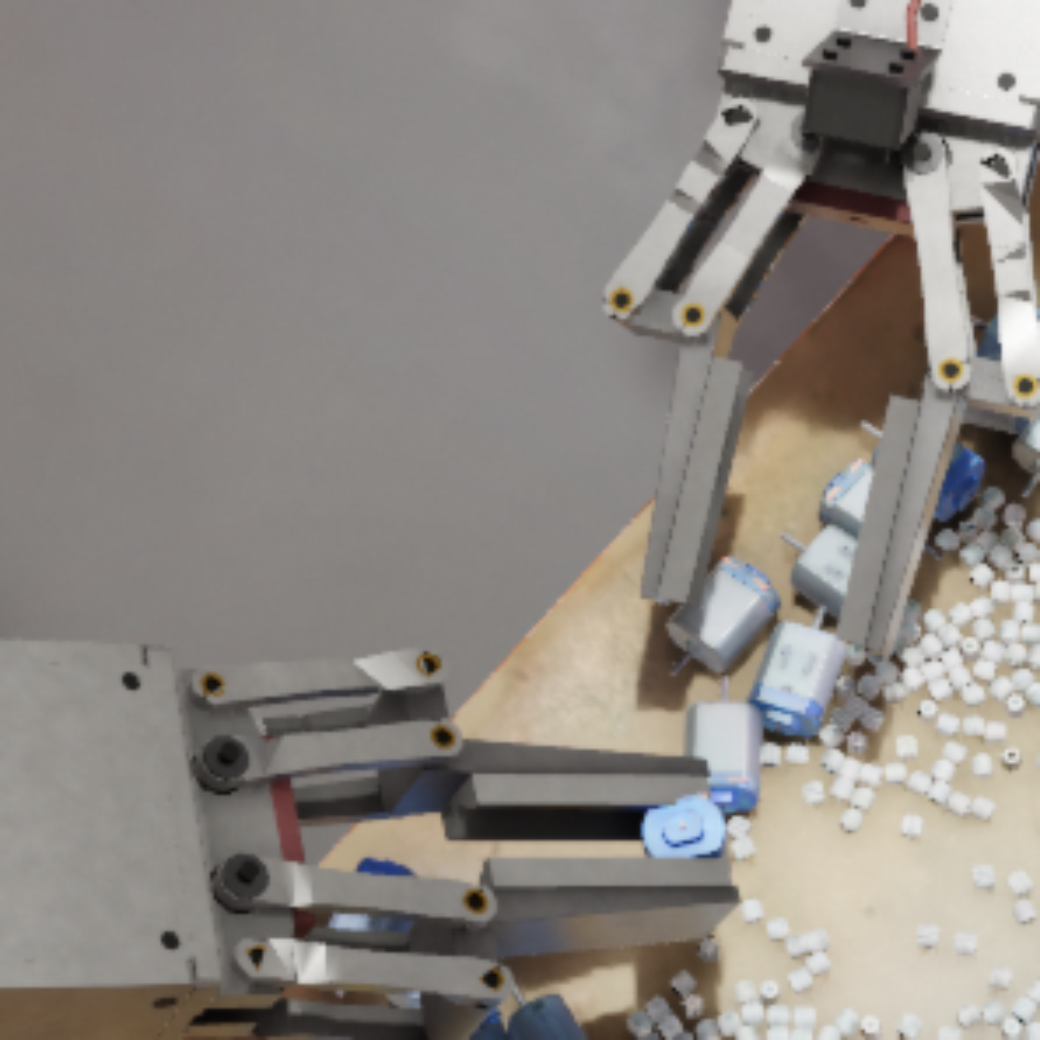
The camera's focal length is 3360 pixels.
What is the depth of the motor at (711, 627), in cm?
85.8
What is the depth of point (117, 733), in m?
0.719
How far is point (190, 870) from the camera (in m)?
0.707
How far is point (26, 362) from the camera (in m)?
1.828
